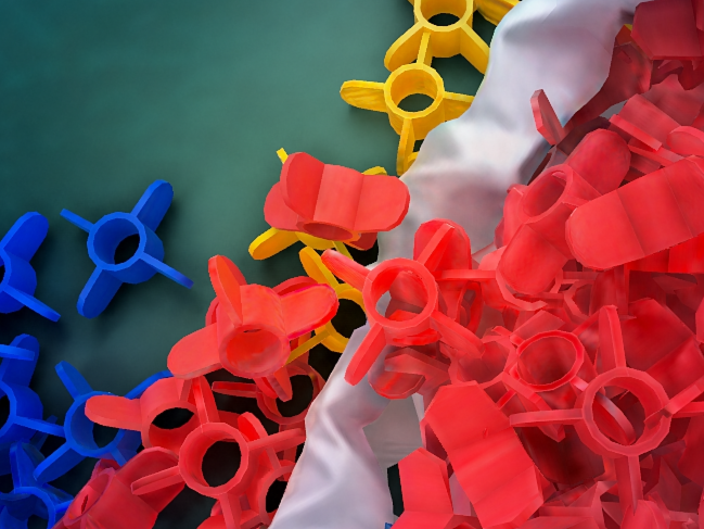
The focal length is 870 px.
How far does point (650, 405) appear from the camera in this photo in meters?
0.226

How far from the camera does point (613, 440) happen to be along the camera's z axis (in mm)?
236

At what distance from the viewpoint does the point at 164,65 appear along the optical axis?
13.54 inches

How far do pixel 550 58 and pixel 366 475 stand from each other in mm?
135

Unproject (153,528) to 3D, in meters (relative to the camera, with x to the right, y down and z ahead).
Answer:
(-0.068, 0.090, 0.299)

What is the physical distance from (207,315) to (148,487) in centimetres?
5.9

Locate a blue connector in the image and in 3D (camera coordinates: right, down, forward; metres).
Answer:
[149, 214], at (-0.074, -0.018, 0.315)

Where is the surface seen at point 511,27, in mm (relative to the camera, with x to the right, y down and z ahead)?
(48, -72, 261)

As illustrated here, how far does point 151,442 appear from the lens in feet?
0.919

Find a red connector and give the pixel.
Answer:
(645, 382)

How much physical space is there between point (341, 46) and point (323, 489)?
6.83 inches

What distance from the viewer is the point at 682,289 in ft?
0.821

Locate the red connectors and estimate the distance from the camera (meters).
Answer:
(132, 496), 0.273 meters

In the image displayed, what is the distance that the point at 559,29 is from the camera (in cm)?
25.4

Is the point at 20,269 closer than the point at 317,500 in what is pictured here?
No

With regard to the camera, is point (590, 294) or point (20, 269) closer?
point (590, 294)

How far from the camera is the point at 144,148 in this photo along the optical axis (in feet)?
1.102

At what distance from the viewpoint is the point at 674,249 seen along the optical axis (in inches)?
9.52
